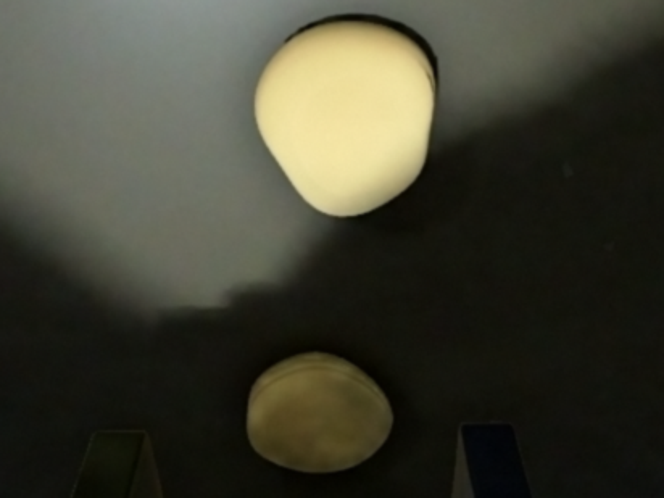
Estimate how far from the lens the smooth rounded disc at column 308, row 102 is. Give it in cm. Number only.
8.5

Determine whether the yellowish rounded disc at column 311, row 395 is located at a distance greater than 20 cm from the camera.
no

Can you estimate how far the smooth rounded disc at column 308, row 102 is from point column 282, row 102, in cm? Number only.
0.3

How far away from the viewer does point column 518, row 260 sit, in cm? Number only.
10.7

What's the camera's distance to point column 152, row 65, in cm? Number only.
9.0

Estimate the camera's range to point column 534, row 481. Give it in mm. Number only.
137

